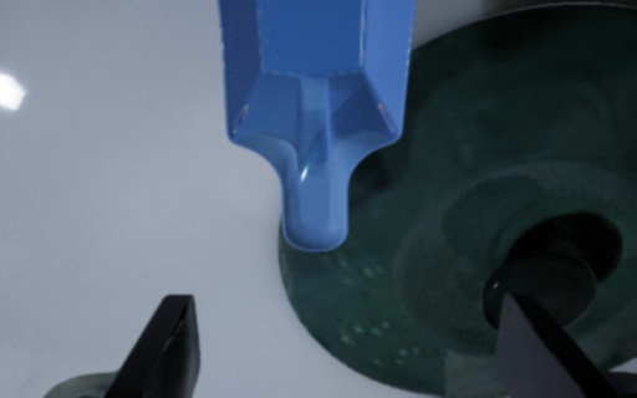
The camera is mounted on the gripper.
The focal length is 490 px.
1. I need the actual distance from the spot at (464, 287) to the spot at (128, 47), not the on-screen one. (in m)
0.20
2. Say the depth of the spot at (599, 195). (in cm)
23
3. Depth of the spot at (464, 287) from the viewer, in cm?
26
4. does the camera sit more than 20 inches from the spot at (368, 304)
no
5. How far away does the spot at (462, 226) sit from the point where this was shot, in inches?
9
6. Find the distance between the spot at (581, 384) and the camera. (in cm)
8
